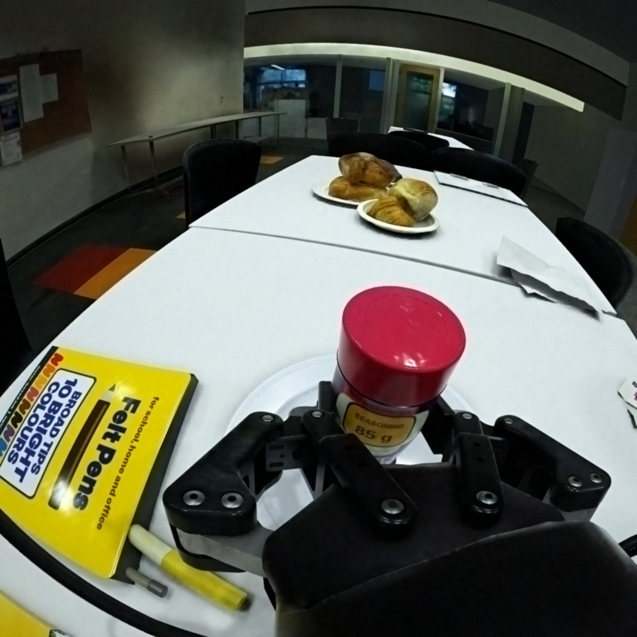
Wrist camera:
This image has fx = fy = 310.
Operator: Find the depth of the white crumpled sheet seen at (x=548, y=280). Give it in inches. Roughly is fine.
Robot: I'd say 15 in.
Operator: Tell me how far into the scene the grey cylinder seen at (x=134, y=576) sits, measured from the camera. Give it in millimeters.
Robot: Looks like 110 mm.
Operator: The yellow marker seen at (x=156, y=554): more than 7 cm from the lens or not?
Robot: Yes.
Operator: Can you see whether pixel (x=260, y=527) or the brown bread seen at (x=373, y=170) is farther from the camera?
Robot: The brown bread seen at (x=373, y=170) is further.
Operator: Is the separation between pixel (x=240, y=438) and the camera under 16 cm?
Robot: Yes.
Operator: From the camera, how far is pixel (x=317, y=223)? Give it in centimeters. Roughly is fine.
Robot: That's 50 cm.
